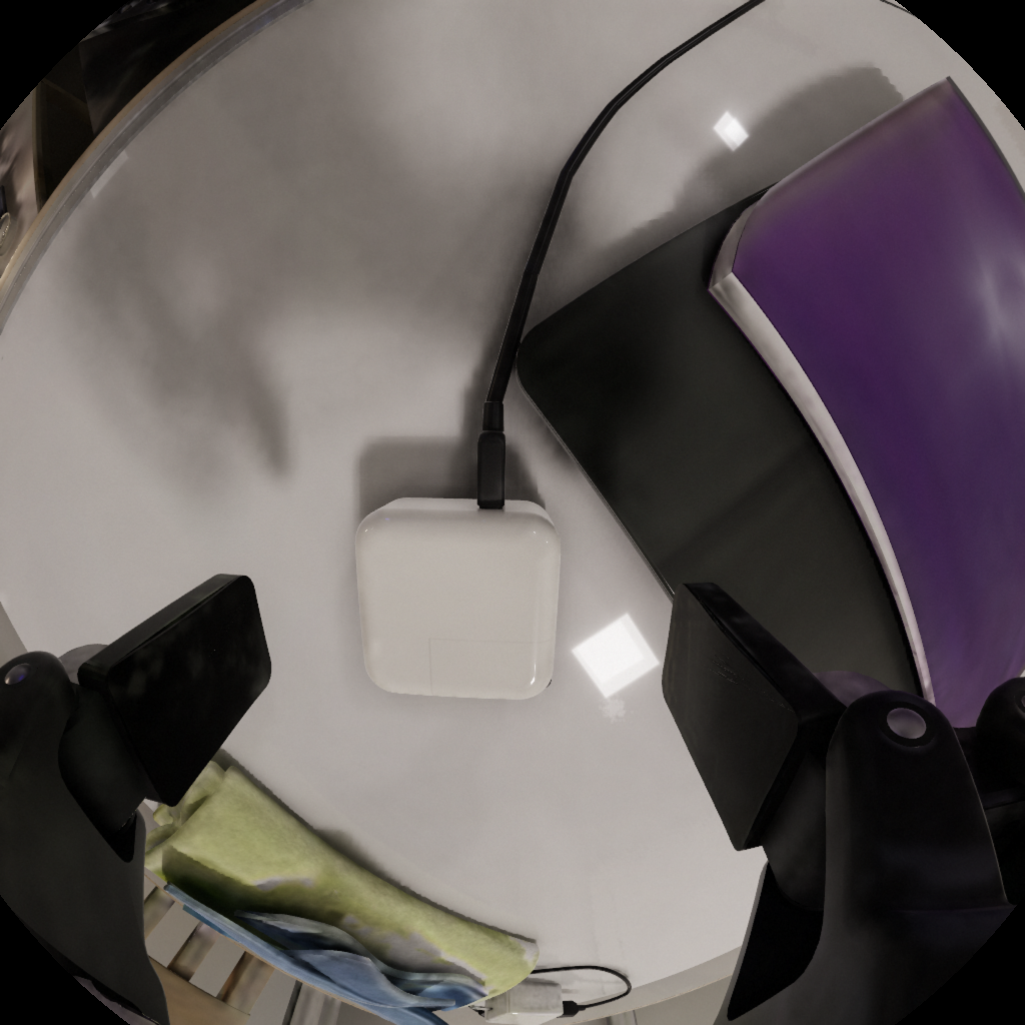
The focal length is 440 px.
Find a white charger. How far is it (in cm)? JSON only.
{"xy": [459, 623], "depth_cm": 9.2}
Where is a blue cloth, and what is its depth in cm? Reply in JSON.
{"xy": [316, 963], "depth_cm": 9.7}
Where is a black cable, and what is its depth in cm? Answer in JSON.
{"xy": [596, 128], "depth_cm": 9.0}
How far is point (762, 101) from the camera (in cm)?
8.7
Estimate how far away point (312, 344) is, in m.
0.10
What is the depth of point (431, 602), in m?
0.09
